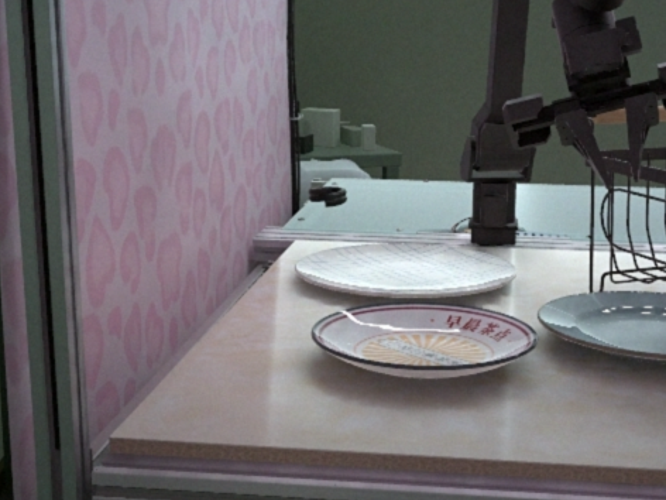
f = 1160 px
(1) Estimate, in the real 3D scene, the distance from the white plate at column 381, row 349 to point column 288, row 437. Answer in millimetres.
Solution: Around 208 millimetres
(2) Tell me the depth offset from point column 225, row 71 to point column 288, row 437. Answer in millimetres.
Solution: Around -562 millimetres
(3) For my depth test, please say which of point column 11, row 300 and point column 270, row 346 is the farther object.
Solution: Point column 270, row 346
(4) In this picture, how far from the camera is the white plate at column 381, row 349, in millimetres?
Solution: Around 1037 millimetres
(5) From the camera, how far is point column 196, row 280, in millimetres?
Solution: Around 1301 millimetres
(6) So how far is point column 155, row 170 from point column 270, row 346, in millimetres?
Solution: Around 219 millimetres
